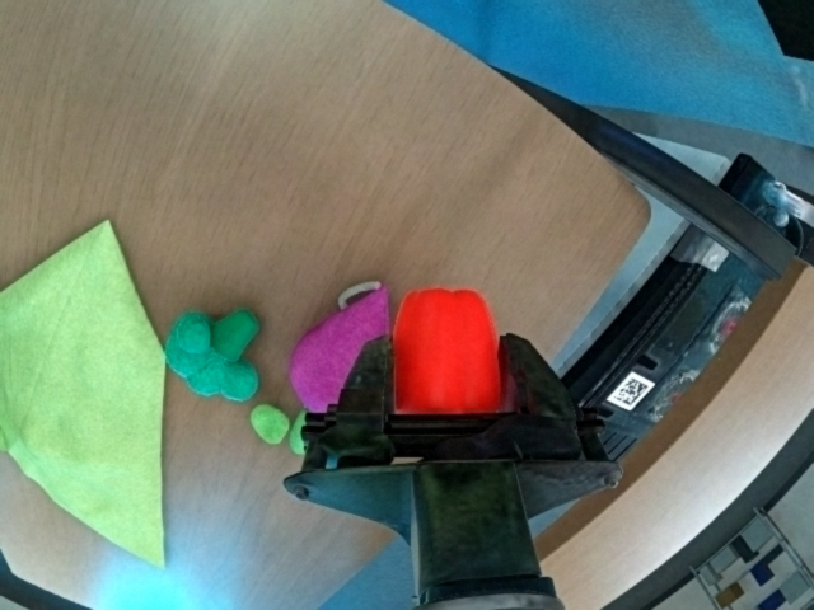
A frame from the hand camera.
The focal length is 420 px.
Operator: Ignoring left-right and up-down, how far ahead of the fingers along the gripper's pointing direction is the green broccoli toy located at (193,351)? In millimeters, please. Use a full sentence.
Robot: The forward distance from the fingertips along the gripper's pointing direction to the green broccoli toy located at (193,351) is 20mm.
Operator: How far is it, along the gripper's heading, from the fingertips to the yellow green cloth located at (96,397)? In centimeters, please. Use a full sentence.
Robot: Ignoring sideways offset, the yellow green cloth located at (96,397) is ahead of the fingertips along the approach axis by 2.0cm.
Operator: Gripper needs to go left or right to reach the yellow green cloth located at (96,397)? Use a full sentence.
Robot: For alignment with the yellow green cloth located at (96,397), the direction of travel is left.
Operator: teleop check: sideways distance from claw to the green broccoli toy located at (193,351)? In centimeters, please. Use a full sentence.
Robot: Centering the tool tip on the green broccoli toy located at (193,351) calls for a sideways translation of 12.1cm to the left.
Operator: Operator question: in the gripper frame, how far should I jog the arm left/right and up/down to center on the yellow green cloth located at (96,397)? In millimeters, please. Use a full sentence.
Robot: Aligning the claw with the yellow green cloth located at (96,397) in the gripper's own frame takes 207mm to the left and 46mm down.
